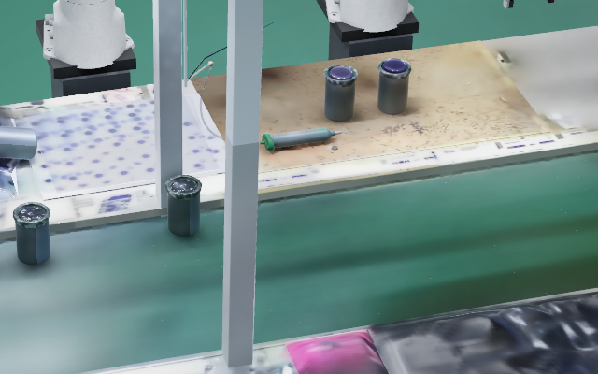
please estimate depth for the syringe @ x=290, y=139 3.97 metres
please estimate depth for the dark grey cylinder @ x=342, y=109 4.05 metres
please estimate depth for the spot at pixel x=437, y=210 3.86 metres
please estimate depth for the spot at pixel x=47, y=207 3.67 metres
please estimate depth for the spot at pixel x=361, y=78 4.21 metres
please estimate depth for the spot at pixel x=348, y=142 4.01 metres
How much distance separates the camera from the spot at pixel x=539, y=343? 3.50 metres
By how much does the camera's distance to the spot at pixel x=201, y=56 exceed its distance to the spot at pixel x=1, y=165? 1.87 metres
